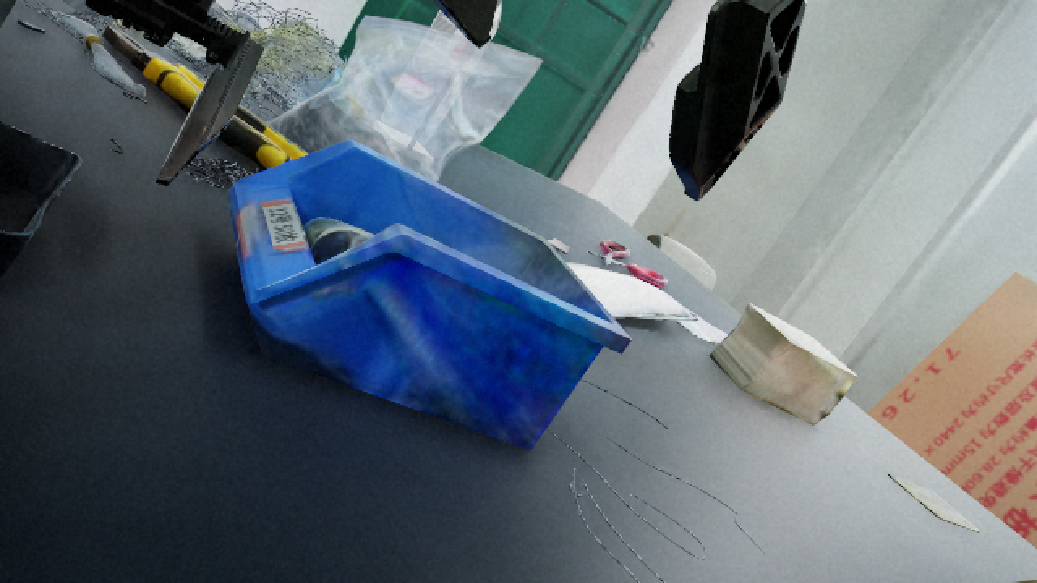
Which is farther away in this picture, the off-white flat card located at (919, 494) or the red-handled scissors? Answer in a sentence. The red-handled scissors are deeper.
is the blue bin located at (371, 311) over 80 mm wide Yep
What's the as-the-crow-flies distance from the red-handled scissors located at (632, 268) to the off-white flat card located at (919, 494) (millimeters)? Tell me briefly. Close to 410 mm.
Estimate depth: the blue bin located at (371, 311). [millimeters] Answer in a sentence. I'd say 421 mm.
